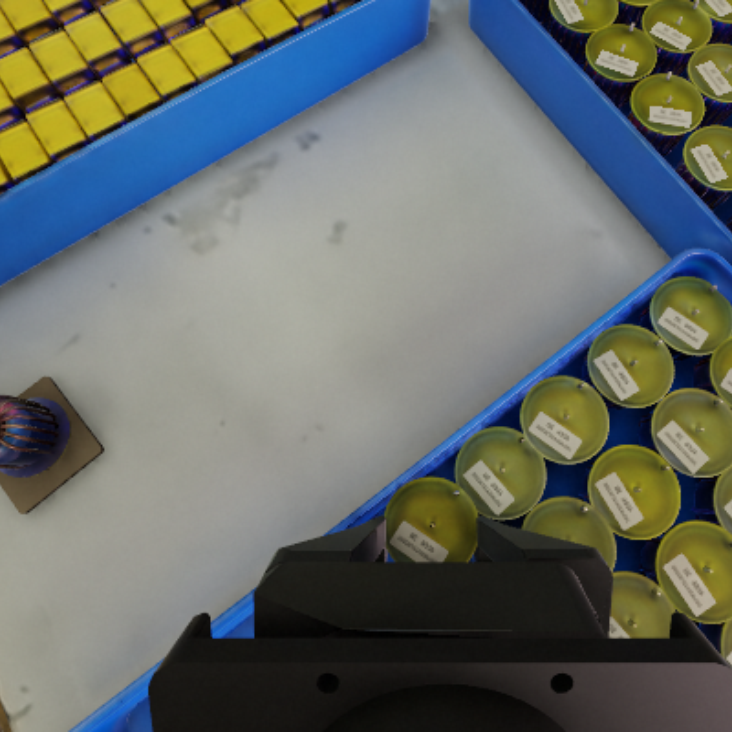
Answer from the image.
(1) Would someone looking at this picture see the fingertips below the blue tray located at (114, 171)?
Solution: yes
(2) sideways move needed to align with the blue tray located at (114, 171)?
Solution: 148 mm left
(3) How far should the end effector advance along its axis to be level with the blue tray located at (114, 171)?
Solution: 66 mm
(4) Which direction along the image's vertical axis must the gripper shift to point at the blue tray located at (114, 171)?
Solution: up
